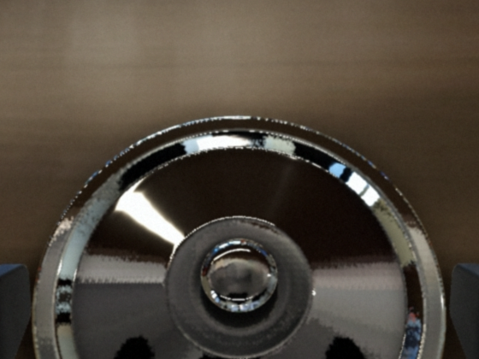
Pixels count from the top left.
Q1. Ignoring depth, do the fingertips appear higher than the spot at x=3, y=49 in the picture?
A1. No.

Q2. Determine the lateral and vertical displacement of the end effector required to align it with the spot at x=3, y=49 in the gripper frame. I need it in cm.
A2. 7.2cm left, then 4.4cm up.

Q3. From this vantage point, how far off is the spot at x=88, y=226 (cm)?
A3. ~15.9cm.

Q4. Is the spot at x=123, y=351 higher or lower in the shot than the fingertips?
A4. Lower.

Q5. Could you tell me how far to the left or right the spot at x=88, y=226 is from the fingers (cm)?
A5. 3.9cm left.

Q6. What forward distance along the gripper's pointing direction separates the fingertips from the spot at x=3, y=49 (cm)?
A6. ~8.3cm.

